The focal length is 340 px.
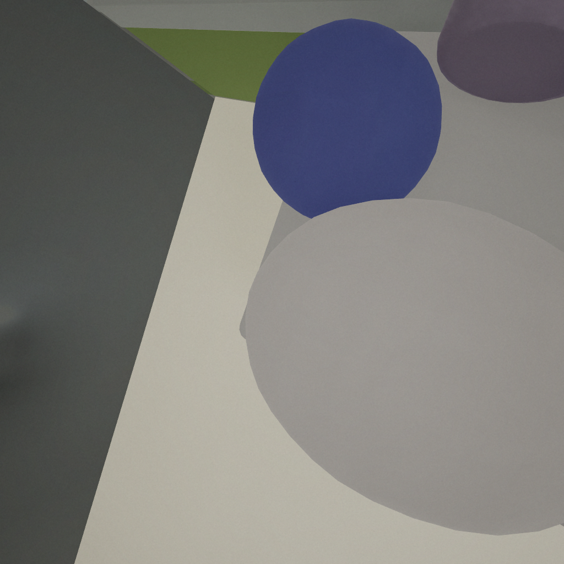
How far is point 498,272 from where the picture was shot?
0.311 ft

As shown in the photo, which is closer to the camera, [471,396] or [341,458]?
[471,396]

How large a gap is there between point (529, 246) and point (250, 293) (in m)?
0.101

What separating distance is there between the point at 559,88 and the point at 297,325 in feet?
0.476

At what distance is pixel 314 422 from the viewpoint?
11.6 cm

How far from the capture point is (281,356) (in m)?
0.124

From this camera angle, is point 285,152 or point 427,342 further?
point 285,152

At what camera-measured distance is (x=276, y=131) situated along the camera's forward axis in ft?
0.471

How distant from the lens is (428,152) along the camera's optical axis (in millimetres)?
146

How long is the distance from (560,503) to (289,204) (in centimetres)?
14.5

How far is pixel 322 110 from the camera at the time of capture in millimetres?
130

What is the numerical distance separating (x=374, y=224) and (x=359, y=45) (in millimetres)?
69

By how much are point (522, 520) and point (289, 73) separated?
16.8 cm

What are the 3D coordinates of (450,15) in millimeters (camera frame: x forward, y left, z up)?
(136, -67, 106)

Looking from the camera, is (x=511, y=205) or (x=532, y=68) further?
(x=511, y=205)

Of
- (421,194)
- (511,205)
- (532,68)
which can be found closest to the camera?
(532,68)

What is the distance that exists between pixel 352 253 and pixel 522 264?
4.8 centimetres

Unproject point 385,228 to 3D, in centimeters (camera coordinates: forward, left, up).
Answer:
(11.2, -3.4, 1.7)

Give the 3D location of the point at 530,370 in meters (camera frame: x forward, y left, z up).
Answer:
(0.087, -0.063, -0.022)

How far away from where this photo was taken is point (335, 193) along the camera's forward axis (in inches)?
5.74

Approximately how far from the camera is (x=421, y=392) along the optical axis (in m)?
0.094

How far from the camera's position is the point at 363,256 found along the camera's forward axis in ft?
0.363

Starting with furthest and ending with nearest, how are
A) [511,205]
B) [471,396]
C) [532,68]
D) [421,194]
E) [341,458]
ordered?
1. [421,194]
2. [511,205]
3. [532,68]
4. [341,458]
5. [471,396]
